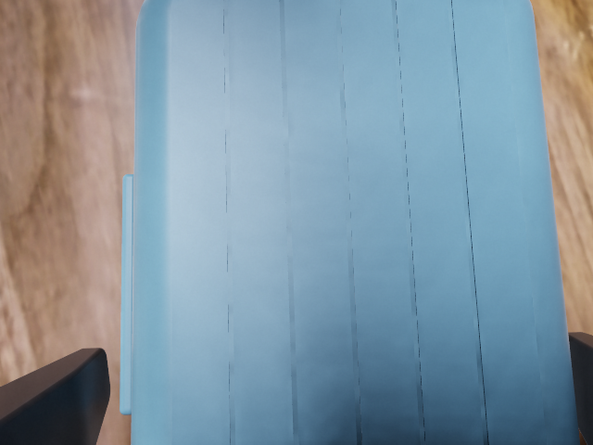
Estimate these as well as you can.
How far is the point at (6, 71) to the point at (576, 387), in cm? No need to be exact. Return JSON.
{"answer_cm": 15}
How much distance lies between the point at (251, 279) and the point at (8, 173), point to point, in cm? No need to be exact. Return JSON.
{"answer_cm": 9}
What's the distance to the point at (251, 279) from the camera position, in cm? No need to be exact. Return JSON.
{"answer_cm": 9}
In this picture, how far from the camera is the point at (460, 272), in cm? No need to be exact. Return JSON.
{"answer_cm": 9}
